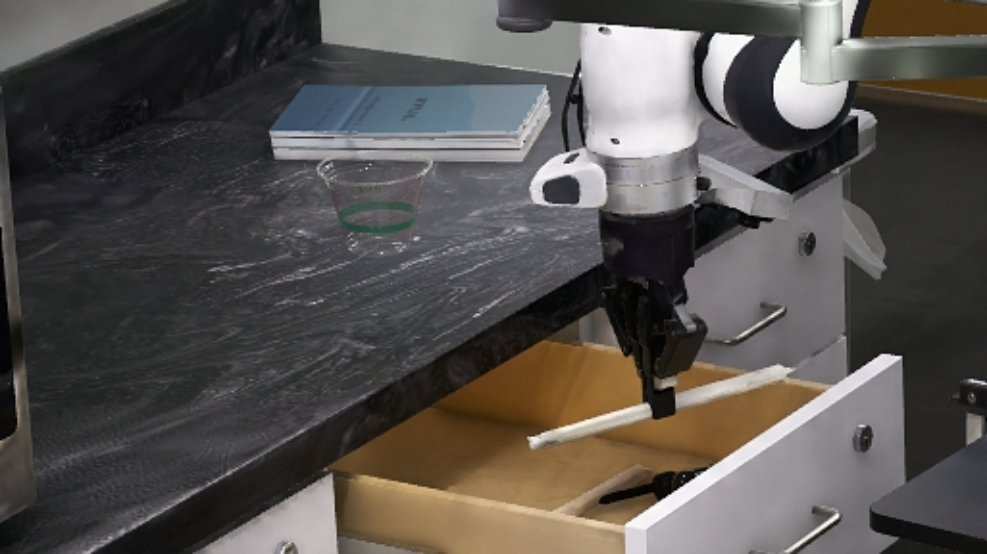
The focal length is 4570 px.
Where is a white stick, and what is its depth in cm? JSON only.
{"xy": [626, 420], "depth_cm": 361.3}
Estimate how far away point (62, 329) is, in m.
3.747
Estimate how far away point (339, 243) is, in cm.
393.0
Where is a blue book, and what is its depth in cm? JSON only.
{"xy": [364, 112], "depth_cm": 420.3}
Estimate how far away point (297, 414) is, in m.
3.539
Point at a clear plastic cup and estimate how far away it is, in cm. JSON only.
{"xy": [368, 204], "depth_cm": 385.9}
